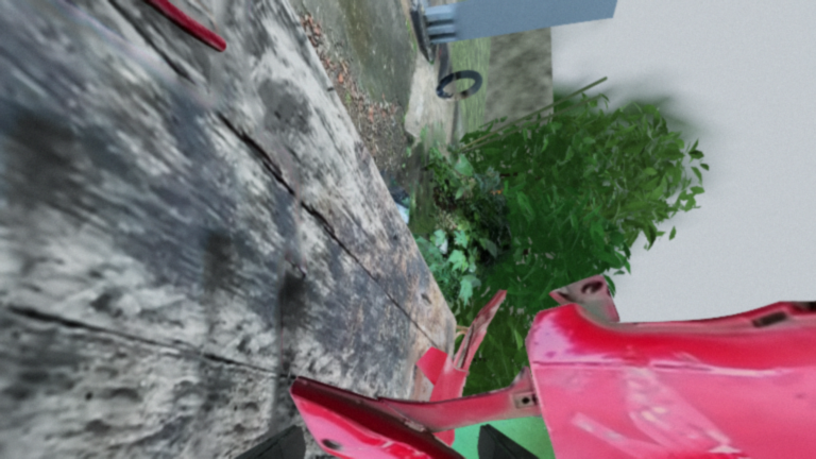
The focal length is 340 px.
**In the photo, does the thin red strip appear to the left of the hand?**
yes

**would 340 mm of forward travel leave the gripper short of the thin red strip**
no

**tool tip to the point at (x=681, y=356), distance please**
191 mm

**would 200 mm of forward travel leave the gripper short of the point at (x=591, y=366)**
no

